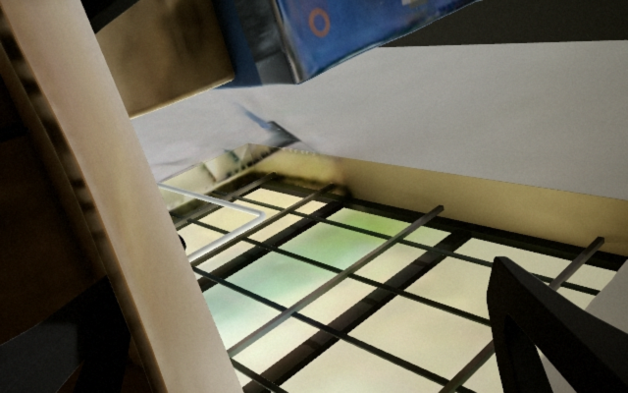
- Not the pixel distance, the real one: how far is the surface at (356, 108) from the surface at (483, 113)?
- About 45.6cm
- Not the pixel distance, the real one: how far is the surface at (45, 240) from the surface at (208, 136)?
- About 169.2cm
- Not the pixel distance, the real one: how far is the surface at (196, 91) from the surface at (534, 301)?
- About 46.7cm
